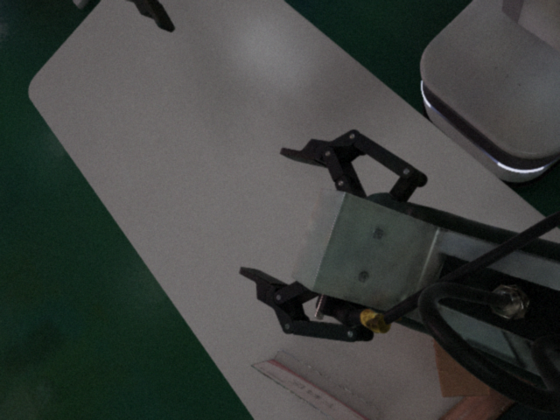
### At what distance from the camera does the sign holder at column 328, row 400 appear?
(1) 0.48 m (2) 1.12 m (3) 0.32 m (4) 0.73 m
4

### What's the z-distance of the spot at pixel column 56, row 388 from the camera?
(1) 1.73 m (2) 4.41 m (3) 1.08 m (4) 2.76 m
1

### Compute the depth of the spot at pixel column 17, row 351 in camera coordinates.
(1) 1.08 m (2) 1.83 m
2

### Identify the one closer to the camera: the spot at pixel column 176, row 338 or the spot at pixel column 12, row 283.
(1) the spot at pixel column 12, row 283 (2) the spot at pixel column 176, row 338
2

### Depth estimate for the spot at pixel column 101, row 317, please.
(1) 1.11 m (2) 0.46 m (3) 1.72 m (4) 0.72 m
3

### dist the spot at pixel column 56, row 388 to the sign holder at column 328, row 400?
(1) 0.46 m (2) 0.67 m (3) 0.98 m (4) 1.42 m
4

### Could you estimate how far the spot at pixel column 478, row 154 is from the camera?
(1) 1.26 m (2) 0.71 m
1

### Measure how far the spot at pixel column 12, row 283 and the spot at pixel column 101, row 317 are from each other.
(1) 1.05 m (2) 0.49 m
2

